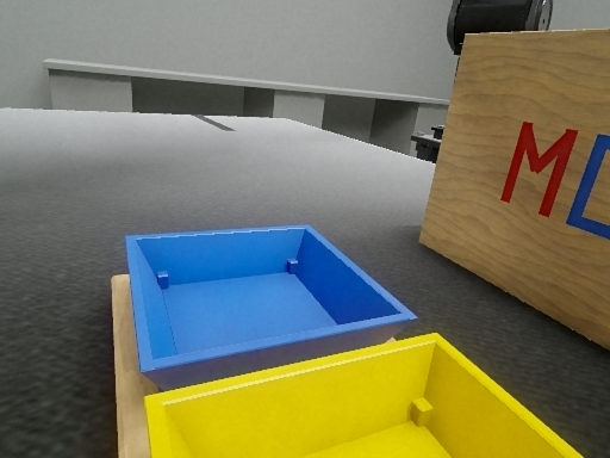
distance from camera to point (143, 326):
78 millimeters
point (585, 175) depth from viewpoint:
130 millimeters
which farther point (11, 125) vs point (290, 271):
Point (11, 125)
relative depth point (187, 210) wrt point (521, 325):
72 millimeters
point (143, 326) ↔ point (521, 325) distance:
124 millimeters
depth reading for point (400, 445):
74 millimeters
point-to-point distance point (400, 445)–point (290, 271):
67 millimeters
